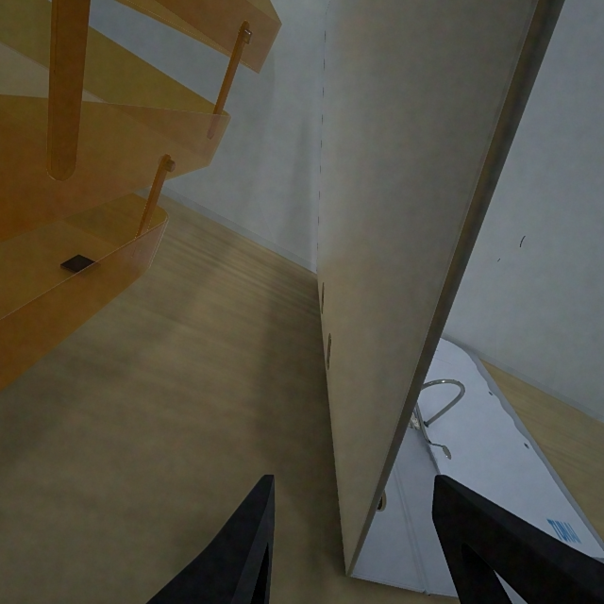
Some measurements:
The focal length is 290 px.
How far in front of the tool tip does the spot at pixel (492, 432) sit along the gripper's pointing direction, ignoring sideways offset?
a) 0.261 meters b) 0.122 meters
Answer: a)
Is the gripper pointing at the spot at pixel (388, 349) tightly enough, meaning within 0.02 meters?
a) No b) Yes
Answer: a)
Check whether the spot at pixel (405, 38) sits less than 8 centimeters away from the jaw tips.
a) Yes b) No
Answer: b)
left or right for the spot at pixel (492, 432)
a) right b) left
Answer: a)
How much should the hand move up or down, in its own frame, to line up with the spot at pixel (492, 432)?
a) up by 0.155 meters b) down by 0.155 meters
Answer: b)
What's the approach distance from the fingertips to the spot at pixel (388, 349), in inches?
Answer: 0.3 inches
